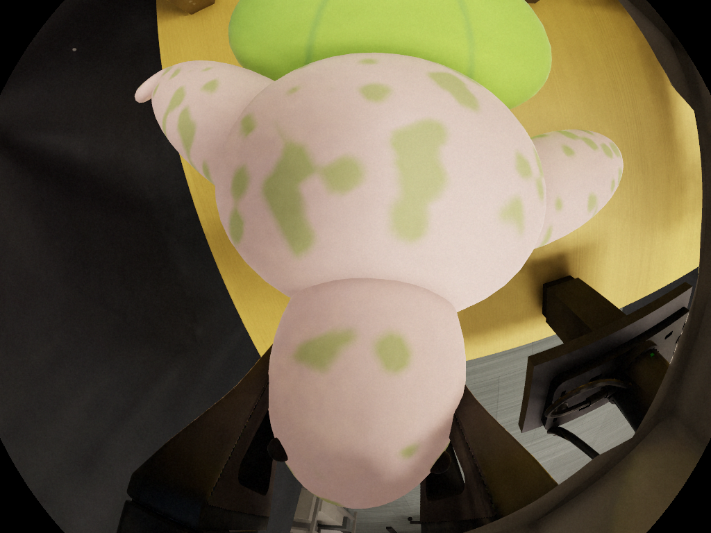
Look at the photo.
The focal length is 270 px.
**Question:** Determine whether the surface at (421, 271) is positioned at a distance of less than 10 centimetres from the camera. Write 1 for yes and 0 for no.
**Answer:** 1

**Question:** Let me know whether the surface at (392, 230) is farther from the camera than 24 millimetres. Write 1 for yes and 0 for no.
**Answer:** 1

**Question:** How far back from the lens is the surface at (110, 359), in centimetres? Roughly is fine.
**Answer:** 51 centimetres

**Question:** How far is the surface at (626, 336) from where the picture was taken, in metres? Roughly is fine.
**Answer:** 0.14 metres

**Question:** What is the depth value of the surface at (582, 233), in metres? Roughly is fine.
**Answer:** 0.26 metres

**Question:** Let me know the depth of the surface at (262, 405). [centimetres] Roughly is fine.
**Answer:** 7 centimetres

